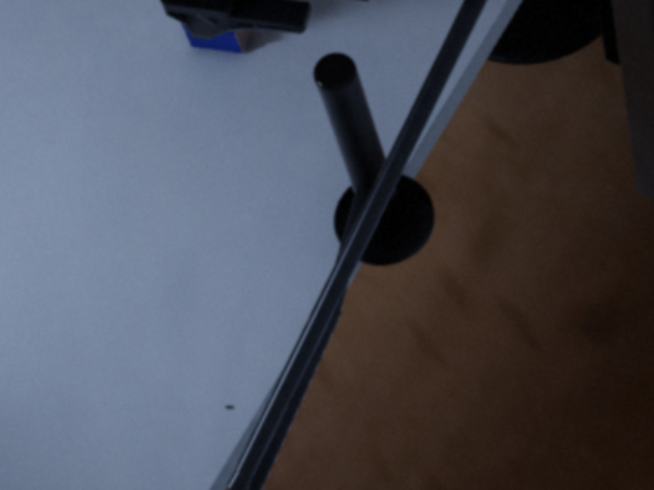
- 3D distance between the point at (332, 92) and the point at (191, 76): 0.9 ft
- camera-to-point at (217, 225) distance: 5.7 ft
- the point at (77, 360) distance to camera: 5.6 ft
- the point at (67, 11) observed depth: 6.0 ft
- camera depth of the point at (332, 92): 5.0 ft
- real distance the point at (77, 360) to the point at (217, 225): 0.4 ft
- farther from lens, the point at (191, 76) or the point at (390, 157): The point at (191, 76)
